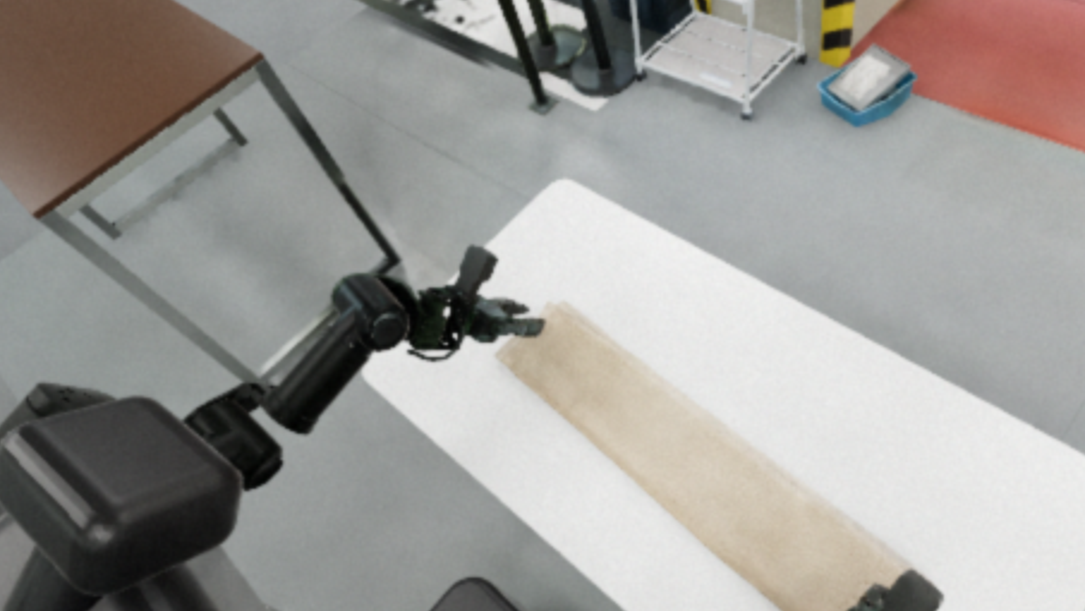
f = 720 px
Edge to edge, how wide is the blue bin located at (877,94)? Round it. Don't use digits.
one foot
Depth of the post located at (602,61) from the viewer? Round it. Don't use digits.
ten feet
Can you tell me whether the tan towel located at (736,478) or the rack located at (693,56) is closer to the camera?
the tan towel
